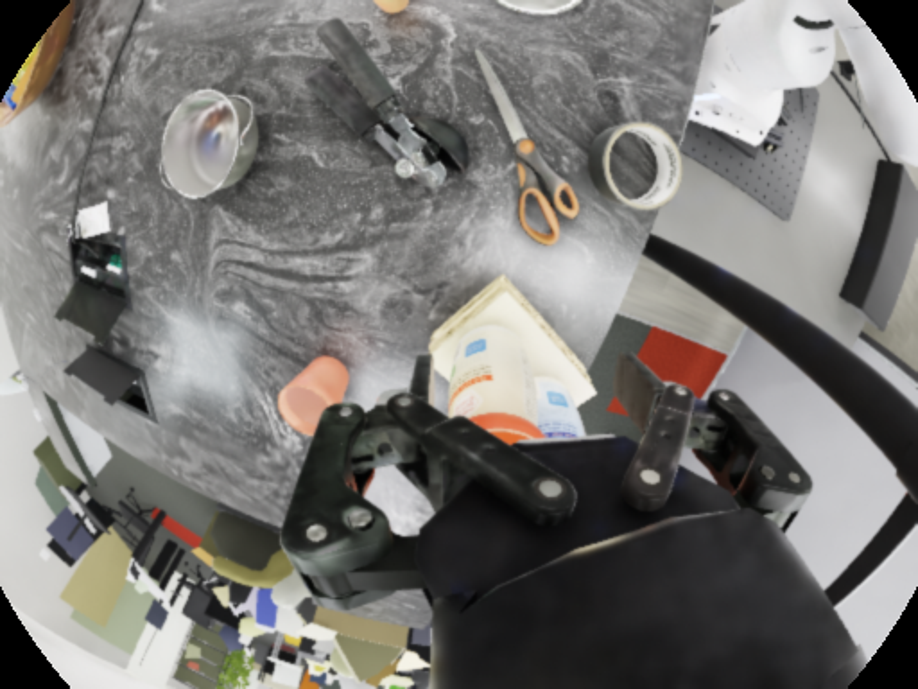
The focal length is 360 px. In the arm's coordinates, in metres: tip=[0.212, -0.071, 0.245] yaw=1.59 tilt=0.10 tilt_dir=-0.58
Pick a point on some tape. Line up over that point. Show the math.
Tape: at (671, 151)
Where the gripper would land: (499, 253)
Error right in the image ≈ 0.166 m
Error up in the image ≈ 0.125 m
Image right, in the arm's axes = (cos(yaw), sin(yaw)) = (cos(1.59), sin(1.59)) = (-0.019, 1.000)
Image up, in the arm's axes = (-sin(yaw), cos(yaw)) = (-1.000, -0.019)
Move = error right · image right + error up · image up = 0.166 · (-0.019, 1.000) + 0.125 · (-1.000, -0.019) = (-0.128, 0.164) m
Goal = tip + move = (0.212, -0.071) + (-0.128, 0.164) = (0.084, 0.093) m
Distance to move = √((-0.128)² + 0.164²) = 0.208 m
Already lined up (within 0.02 m)? 0.208 ≥ 0.02, so no
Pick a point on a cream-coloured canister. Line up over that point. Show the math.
Cream-coloured canister: at (502, 365)
Where the gripper would land: (499, 253)
Error right in the image ≈ -0.002 m
Error up in the image ≈ -0.056 m
Image right, in the arm's axes = (cos(yaw), sin(yaw)) = (cos(1.59), sin(1.59)) = (-0.019, 1.000)
Image up, in the arm's axes = (-sin(yaw), cos(yaw)) = (-1.000, -0.019)
Move = error right · image right + error up · image up = -0.002 · (-0.019, 1.000) + (-0.056) · (-1.000, -0.019) = (0.056, -0.001) m
Goal = tip + move = (0.212, -0.071) + (0.056, -0.001) = (0.268, -0.072) m
Distance to move = √(0.056² + (-0.001)²) = 0.056 m
Already lined up (within 0.02 m)? 0.056 ≥ 0.02, so no
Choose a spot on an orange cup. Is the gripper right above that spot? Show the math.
Orange cup: at (323, 392)
Where the gripper would land: (499, 253)
Error right in the image ≈ -0.191 m
Error up in the image ≈ -0.132 m
Image right, in the arm's axes = (cos(yaw), sin(yaw)) = (cos(1.59), sin(1.59)) = (-0.019, 1.000)
Image up, in the arm's axes = (-sin(yaw), cos(yaw)) = (-1.000, -0.019)
Move = error right · image right + error up · image up = -0.191 · (-0.019, 1.000) + (-0.132) · (-1.000, -0.019) = (0.136, -0.188) m
Goal = tip + move = (0.212, -0.071) + (0.136, -0.188) = (0.348, -0.259) m
Distance to move = √(0.136² + (-0.188)²) = 0.232 m
Lined up (within 0.02 m)? 0.232 ≥ 0.02, so no
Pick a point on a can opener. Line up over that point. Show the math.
Can opener: at (436, 135)
Where the gripper would land: (499, 253)
Error right in the image ≈ -0.060 m
Error up in the image ≈ 0.122 m
Image right, in the arm's axes = (cos(yaw), sin(yaw)) = (cos(1.59), sin(1.59)) = (-0.019, 1.000)
Image up, in the arm's axes = (-sin(yaw), cos(yaw)) = (-1.000, -0.019)
Move = error right · image right + error up · image up = -0.060 · (-0.019, 1.000) + 0.122 · (-1.000, -0.019) = (-0.121, -0.062) m
Goal = tip + move = (0.212, -0.071) + (-0.121, -0.062) = (0.091, -0.133) m
Distance to move = √((-0.121)² + (-0.062)²) = 0.136 m
Already lined up (within 0.02 m)? 0.136 ≥ 0.02, so no
